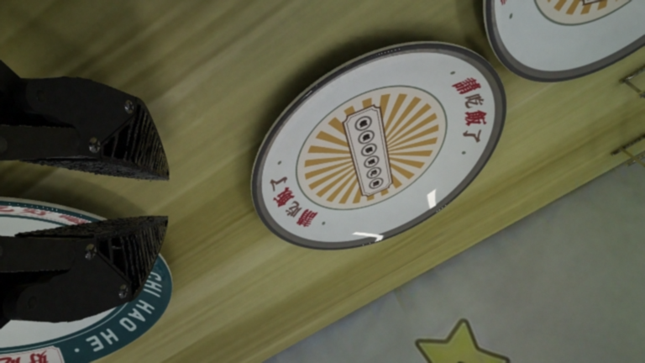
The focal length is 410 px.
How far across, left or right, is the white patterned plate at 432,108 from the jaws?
Right by 144 mm
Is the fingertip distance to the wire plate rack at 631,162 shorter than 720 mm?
Yes
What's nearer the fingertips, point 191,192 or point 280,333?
Point 191,192
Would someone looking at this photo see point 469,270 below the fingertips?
Yes
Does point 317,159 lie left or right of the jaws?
Right
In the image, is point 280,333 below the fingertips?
Yes
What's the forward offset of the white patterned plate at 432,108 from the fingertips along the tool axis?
83 mm
